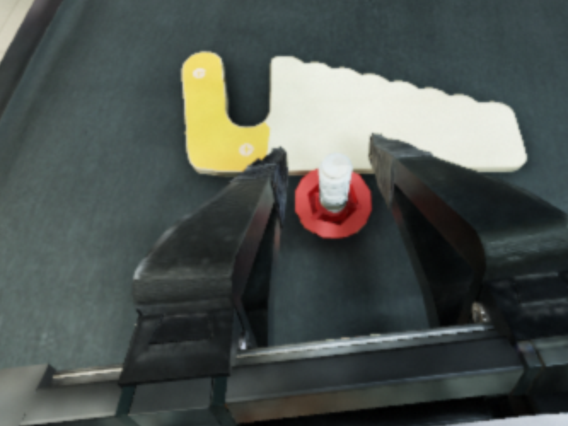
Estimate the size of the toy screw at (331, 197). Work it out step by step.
Physical size ~ 3.3 cm
Endpoints: (308, 173), (361, 227)
Size in pixels = sqrt((361 - 308)**2 + (227 - 173)**2) = 76 px
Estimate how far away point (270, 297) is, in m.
0.109
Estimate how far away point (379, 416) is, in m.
0.079
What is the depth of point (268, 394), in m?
0.062
